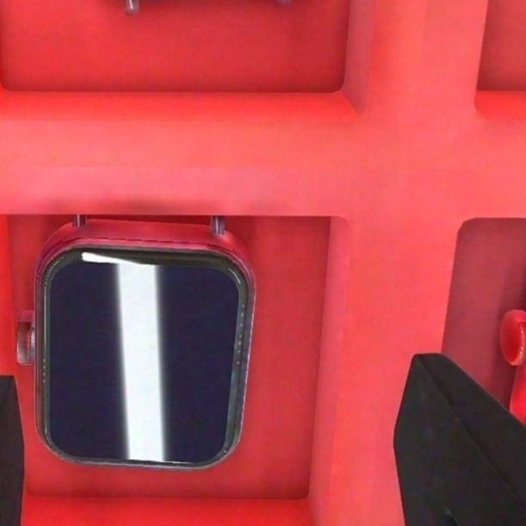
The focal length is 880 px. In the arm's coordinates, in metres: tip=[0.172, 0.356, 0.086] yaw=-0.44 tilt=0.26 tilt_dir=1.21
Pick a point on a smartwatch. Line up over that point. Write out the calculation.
Smartwatch: at (174, 381)
Where the gripper would land: (195, 202)
Error right in the picture ≈ -0.003 m
Error up in the picture ≈ -0.027 m
Picture right, in the arm's axes = (cos(yaw), sin(yaw)) = (cos(-0.44), sin(-0.44)) = (0.905, -0.426)
Picture up, in the arm's axes = (-sin(yaw), cos(yaw)) = (0.426, 0.905)
Move = error right × picture right + error up × picture up = -0.003 × (0.905, -0.426) + (-0.027) × (0.426, 0.905) = (-0.014, -0.023) m
Target = tip + move = (0.172, 0.356) + (-0.014, -0.023) = (0.158, 0.333) m
Distance to move = √((-0.014)² + (-0.023)²) = 0.027 m
Lined up to begin with (within 0.02 m)? 0.027 ≥ 0.02, so no
